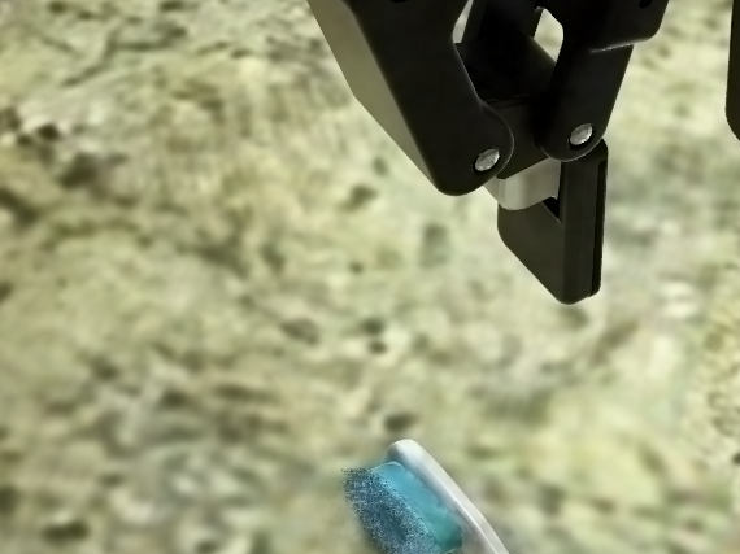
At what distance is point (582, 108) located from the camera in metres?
0.607

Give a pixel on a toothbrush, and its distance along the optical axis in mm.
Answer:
[426, 526], 731 mm

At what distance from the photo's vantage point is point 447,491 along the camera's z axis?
2.414ft

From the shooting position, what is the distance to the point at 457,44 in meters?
0.613

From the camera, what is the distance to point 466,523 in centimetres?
73.3

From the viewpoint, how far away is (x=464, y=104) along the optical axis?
1.929ft

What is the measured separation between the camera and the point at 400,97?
1.900 feet

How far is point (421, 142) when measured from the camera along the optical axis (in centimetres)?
58.9
